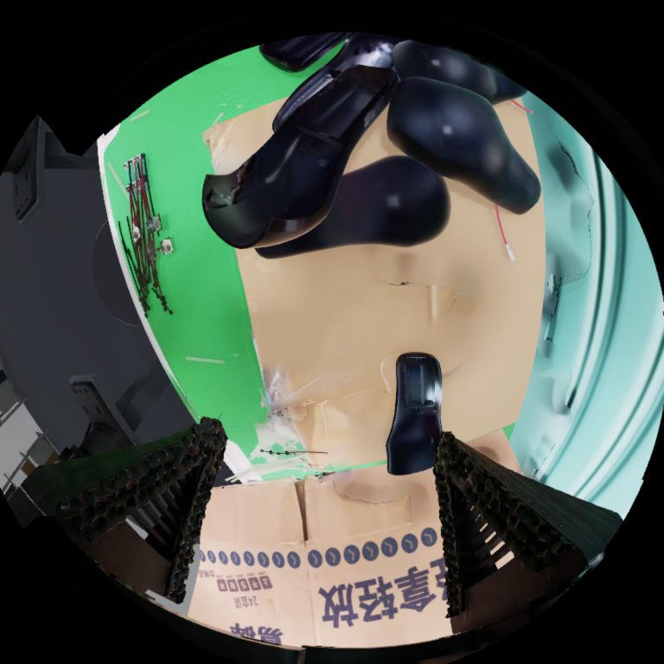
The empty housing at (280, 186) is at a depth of 0.144 m.
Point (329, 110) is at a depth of 0.116 m.
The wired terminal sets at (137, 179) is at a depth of 0.140 m.
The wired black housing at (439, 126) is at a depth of 0.089 m.
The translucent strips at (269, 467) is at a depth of 0.291 m.
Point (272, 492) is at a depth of 0.294 m.
